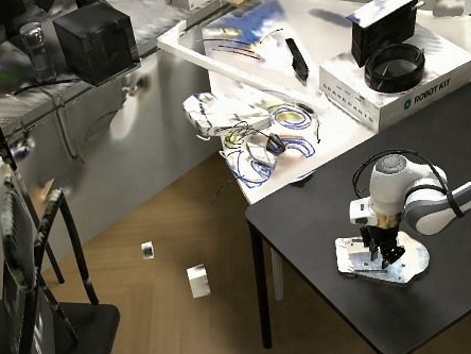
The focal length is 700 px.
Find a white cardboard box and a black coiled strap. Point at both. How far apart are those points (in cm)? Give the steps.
White cardboard box: pixel (446, 69), depth ≈ 234.8 cm
Black coiled strap: pixel (398, 61), depth ≈ 239.2 cm
Gap across the image ≈ 15.3 cm
Depth gap = 239.2 − 234.8 = 4.4 cm
Straight-line distance = √(gap across the image² + depth gap²) = √(15.3² + 4.4²) = 15.9 cm
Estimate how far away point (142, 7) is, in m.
2.97
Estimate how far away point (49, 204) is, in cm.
195.9
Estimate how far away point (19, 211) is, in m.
1.75
